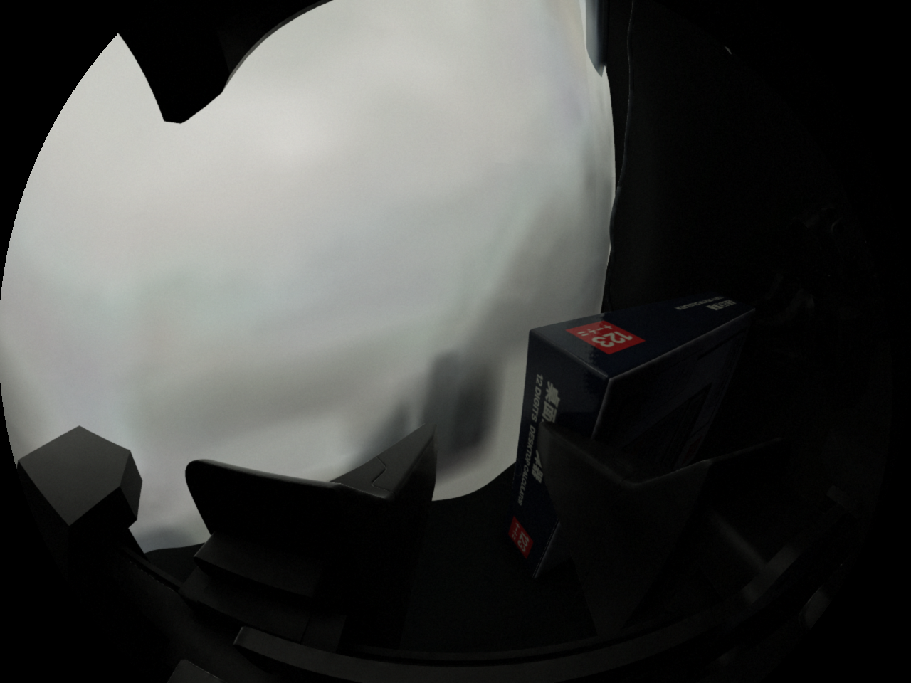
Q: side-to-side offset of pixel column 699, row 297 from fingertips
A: Right: 6in.
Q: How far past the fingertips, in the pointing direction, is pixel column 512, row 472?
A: 4in.
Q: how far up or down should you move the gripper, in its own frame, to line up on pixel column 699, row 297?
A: Up: 2in.
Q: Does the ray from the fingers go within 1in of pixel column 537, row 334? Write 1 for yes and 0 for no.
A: 0
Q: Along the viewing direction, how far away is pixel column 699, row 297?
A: 6in.
